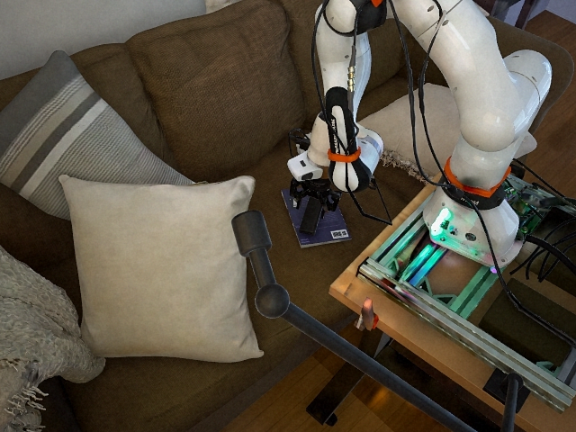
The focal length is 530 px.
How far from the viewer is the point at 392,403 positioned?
1737 millimetres

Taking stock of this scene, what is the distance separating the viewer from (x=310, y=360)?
181.7 cm

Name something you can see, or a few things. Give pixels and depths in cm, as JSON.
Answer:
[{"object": "dark remote", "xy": [312, 211], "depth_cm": 157.9}, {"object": "grey striped pillow", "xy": [103, 155], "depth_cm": 126.7}, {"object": "cream pillow", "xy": [169, 256], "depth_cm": 116.8}]

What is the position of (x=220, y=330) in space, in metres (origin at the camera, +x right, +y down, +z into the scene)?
(-0.157, 0.264, 1.214)

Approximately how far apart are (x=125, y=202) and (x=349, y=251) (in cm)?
65.2

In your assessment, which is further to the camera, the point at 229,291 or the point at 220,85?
the point at 220,85

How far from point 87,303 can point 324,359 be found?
91.2cm

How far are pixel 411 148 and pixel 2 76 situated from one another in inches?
48.21

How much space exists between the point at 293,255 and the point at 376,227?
10.71 inches

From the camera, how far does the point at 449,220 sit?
115.7 centimetres

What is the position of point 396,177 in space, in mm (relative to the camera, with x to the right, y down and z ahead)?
(359, -127, 1771)

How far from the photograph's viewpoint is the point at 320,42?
3.600 ft

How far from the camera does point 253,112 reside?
166.6 cm

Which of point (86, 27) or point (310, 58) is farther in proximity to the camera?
point (310, 58)

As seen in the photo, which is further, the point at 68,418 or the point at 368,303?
the point at 68,418

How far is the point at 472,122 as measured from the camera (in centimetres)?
91.6

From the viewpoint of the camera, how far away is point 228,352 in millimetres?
1240

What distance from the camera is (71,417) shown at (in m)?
1.33
